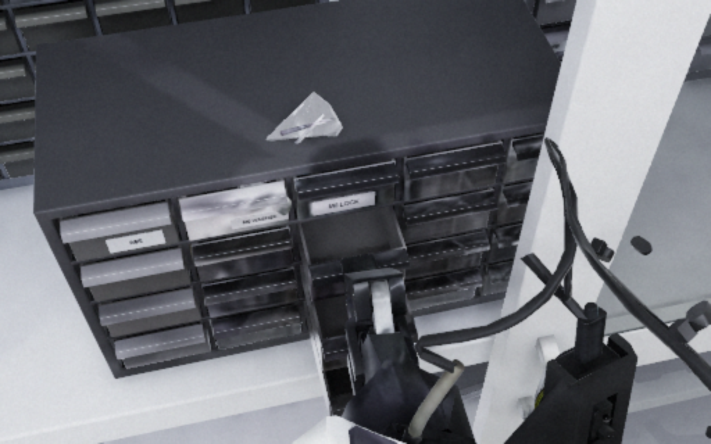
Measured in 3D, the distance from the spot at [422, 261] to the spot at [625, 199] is 15 centimeters.
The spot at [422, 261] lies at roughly 59 centimeters from the camera.
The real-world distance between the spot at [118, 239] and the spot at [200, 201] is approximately 6 centimeters.
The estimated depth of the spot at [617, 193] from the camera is 50 centimeters.
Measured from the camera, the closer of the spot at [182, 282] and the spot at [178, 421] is the spot at [182, 282].
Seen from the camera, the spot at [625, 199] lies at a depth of 50 centimeters.
